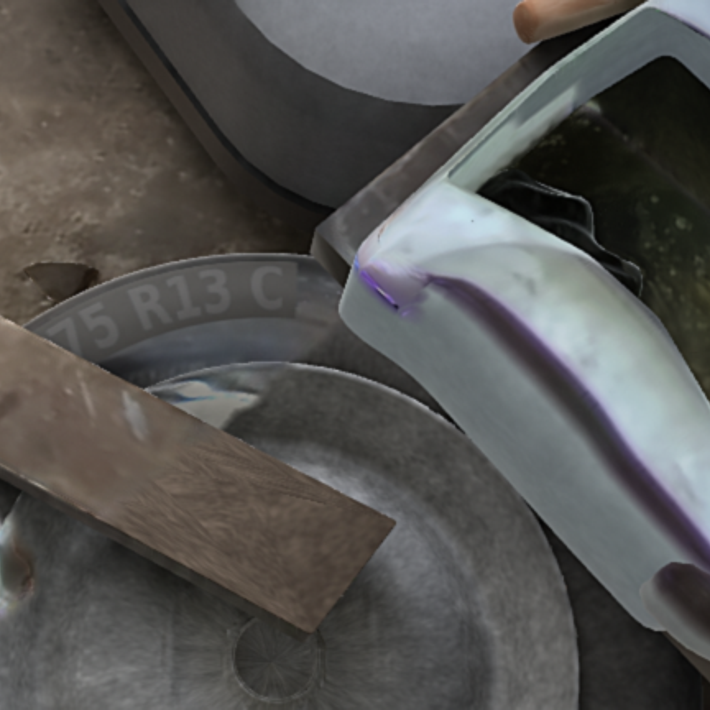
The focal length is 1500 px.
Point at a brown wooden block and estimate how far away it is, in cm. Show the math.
Position in the image: (81, 423)
Edge pixels: (101, 532), (171, 404)
Size in pixels = √((171 − 101)² + (532 − 404)²) = 146 px
Actual size ≈ 9.0 cm
Depth = focal length × actual size ÷ size in pixels = 1500 × 9.0 ÷ 146 = 92.5 cm
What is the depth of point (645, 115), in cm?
67.3
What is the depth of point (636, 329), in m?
0.559
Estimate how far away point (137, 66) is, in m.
1.246
